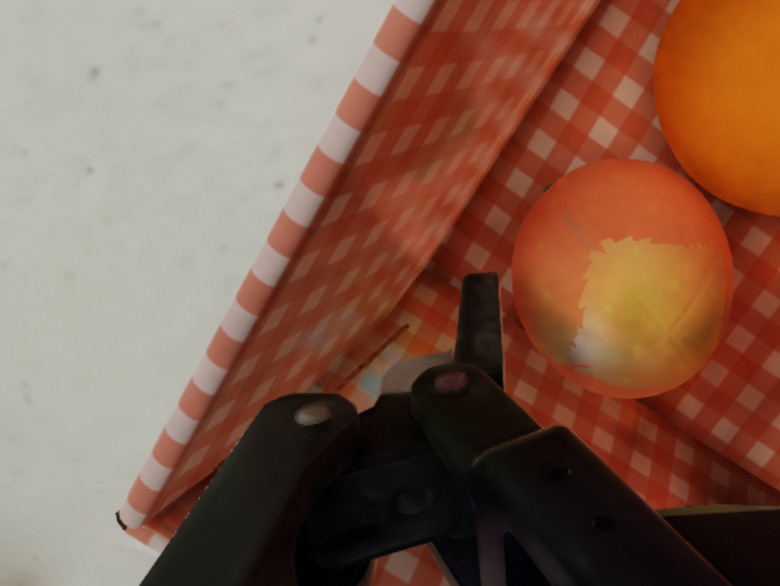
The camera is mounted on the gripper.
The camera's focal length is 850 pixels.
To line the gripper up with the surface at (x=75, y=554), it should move 166 mm left and 125 mm down.
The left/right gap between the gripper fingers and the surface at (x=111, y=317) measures 140 mm left.
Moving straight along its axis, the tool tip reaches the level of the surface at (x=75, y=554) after 73 mm.
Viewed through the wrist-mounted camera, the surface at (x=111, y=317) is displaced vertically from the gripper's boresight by 39 mm down.
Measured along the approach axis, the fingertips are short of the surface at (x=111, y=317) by 68 mm.
